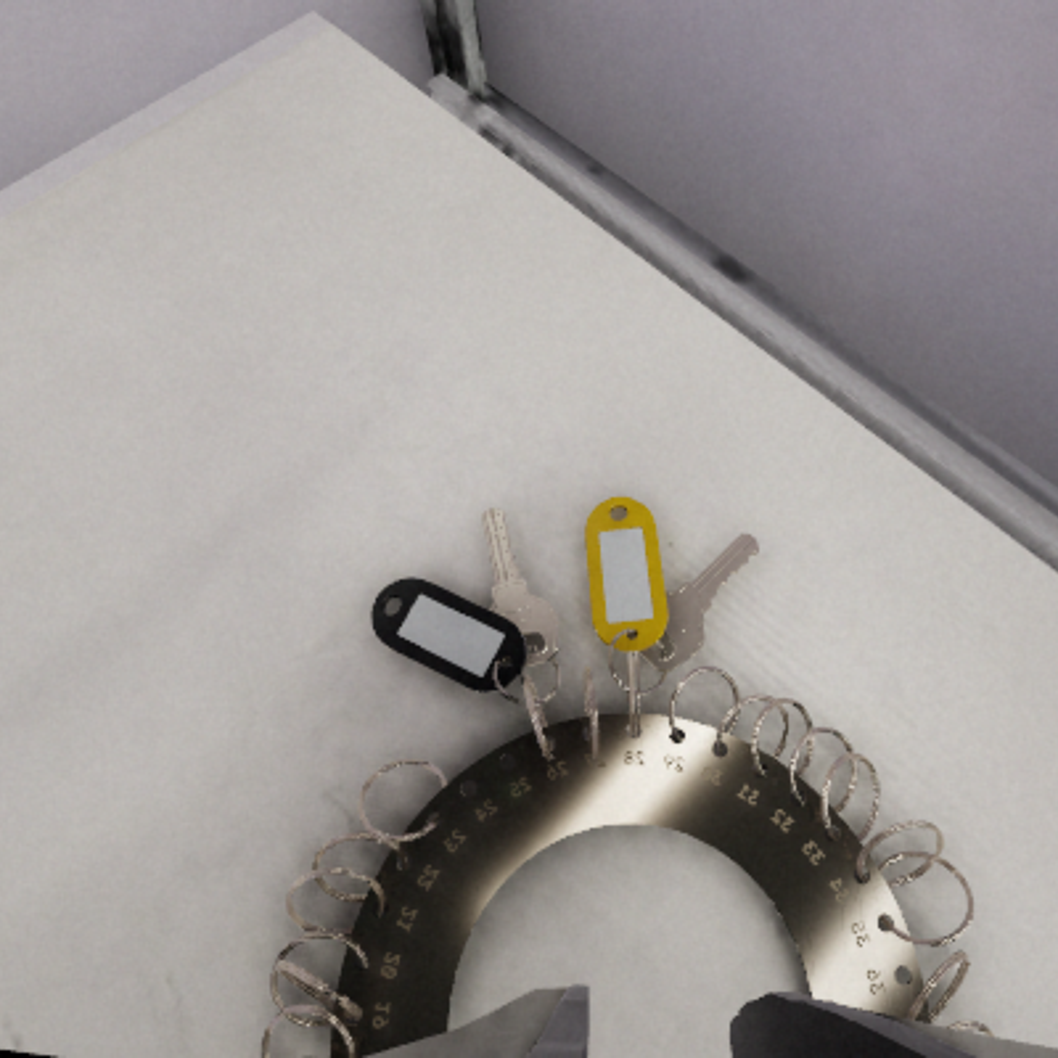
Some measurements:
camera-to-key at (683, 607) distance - 197 millimeters
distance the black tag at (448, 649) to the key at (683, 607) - 69 millimeters
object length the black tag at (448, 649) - 49 millimeters
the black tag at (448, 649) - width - 21 millimeters
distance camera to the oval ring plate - 161 millimeters
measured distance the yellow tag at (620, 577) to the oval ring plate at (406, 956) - 110 millimeters
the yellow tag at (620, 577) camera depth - 199 millimeters
